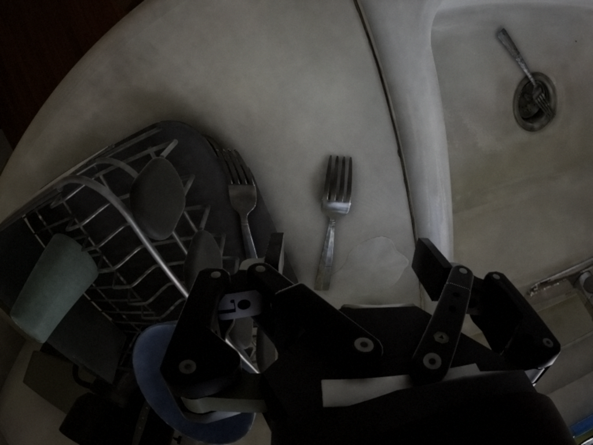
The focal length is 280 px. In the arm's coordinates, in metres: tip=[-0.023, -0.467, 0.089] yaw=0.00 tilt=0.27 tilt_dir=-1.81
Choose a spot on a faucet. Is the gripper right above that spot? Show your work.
Faucet: at (569, 277)
Going straight down, the gripper lands at: (341, 173)
Offset right in the image: about 0.415 m
Offset up in the image: about -0.122 m
Image right, in the arm's axes = (cos(yaw), sin(yaw)) = (cos(0.00), sin(0.00)) = (1.000, 0.000)
Image up, in the arm's axes = (-sin(yaw), cos(yaw)) = (0.000, 1.000)
Move = offset right * image right + offset up * image up = 0.415 * (1.000, 0.000) + (-0.122) * (0.000, 1.000) = (0.415, -0.122) m
Target = tip + move = (-0.023, -0.467) + (0.415, -0.122) = (0.392, -0.589) m
Distance to move = sqrt(0.415^2 + (-0.122)^2) = 0.433 m
Lined up (within 0.02 m)? 0.433 >= 0.02, so no
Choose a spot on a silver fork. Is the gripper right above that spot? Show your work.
Silver fork: at (326, 260)
Going straight down, the gripper lands at: (341, 173)
Offset right in the image: about -0.003 m
Offset up in the image: about -0.116 m
Image right, in the arm's axes = (cos(yaw), sin(yaw)) = (cos(0.00), sin(0.00)) = (1.000, 0.000)
Image up, in the arm's axes = (-sin(yaw), cos(yaw)) = (0.000, 1.000)
Move = offset right * image right + offset up * image up = -0.003 * (1.000, 0.000) + (-0.116) * (0.000, 1.000) = (-0.003, -0.116) m
Target = tip + move = (-0.023, -0.467) + (-0.003, -0.116) = (-0.026, -0.583) m
Distance to move = sqrt((-0.003)^2 + (-0.116)^2) = 0.116 m
Lined up (within 0.02 m)? 0.116 >= 0.02, so no
